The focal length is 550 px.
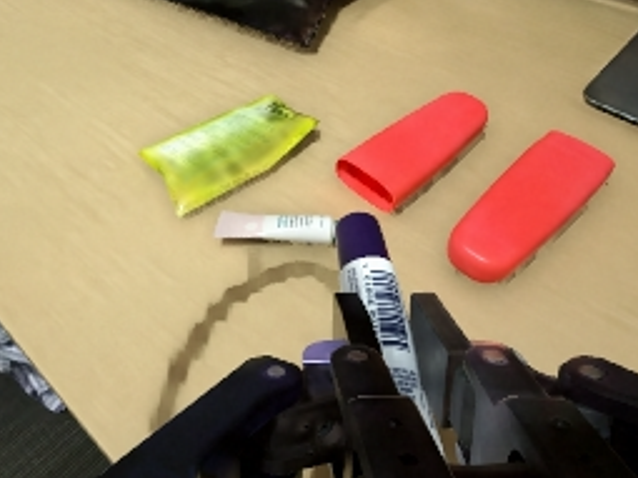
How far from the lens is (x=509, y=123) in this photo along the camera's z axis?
36.0 cm

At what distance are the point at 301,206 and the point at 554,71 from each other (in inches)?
8.89

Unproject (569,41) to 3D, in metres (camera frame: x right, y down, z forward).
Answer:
(0.188, -0.152, 0.428)

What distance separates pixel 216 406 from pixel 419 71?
1.115 feet

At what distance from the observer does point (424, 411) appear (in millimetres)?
154

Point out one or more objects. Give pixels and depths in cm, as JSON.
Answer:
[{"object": "red case", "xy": [574, 176], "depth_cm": 30.2}, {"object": "yellow packet", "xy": [193, 173], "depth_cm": 30.1}]

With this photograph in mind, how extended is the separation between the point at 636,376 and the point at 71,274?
23.9 centimetres

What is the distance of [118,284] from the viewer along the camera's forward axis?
26.4 centimetres

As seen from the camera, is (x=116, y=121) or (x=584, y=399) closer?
(x=584, y=399)

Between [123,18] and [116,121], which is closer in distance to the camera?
[116,121]

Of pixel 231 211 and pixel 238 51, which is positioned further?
pixel 238 51

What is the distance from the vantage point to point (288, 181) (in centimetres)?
31.5

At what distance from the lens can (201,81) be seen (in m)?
0.374

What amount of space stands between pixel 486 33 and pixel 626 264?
223 millimetres

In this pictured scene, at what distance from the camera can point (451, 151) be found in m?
0.316

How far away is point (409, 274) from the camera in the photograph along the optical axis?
10.97 inches

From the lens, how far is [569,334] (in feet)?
0.862

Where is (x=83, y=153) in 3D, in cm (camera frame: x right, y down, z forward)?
(-14.5, -5.2, 32.1)
